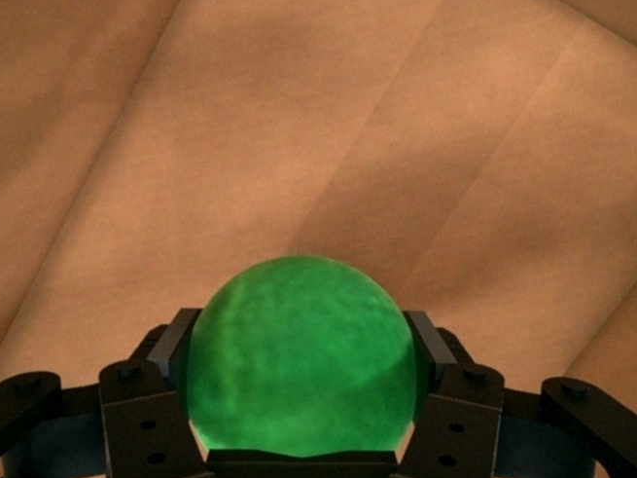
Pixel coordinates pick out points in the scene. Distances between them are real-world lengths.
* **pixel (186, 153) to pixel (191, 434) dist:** 143 mm
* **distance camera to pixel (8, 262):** 175 mm
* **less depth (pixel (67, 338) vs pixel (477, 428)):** pixel (477, 428)
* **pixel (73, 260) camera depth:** 212 mm
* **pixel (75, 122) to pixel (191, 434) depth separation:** 83 mm
